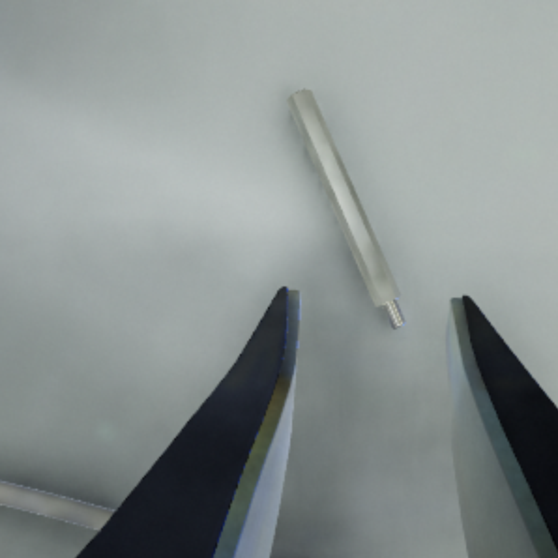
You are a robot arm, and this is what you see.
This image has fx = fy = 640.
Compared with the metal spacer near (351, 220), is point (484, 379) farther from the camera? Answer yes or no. No
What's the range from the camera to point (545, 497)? About 2.5 inches.
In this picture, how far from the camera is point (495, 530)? The depth is 2.9 inches.
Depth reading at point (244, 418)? 2.9 inches, roughly.
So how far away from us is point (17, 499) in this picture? I'd say 4.9 inches.
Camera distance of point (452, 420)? That's 3.6 inches.
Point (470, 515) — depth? 3.2 inches.
